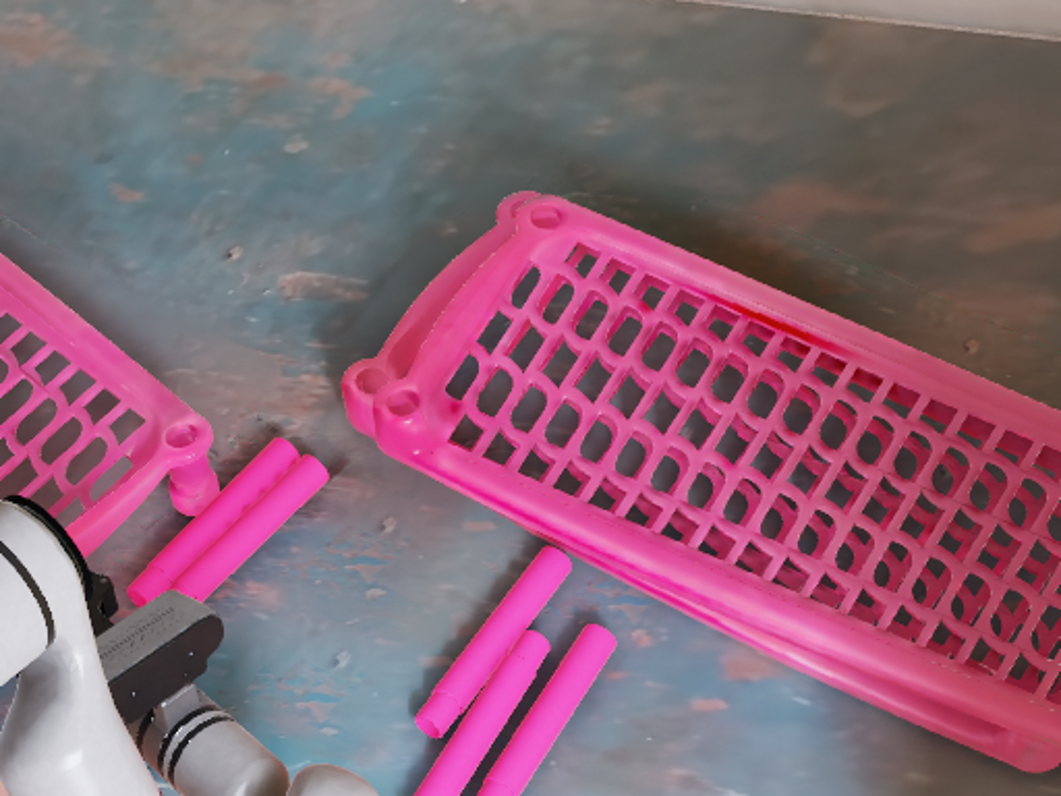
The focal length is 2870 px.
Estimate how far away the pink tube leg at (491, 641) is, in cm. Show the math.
Actual span ≈ 16.6 cm
Opposite edges: (424, 731), (561, 551)
Span in the image = √((561 − 424)² + (731 − 551)²) = 226 px
Depth = focal length × actual span ÷ span in the image = 2870 × 16.6 ÷ 226 = 210.8 cm
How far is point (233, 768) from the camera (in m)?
1.782
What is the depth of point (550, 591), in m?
2.048
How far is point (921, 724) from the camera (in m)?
1.963
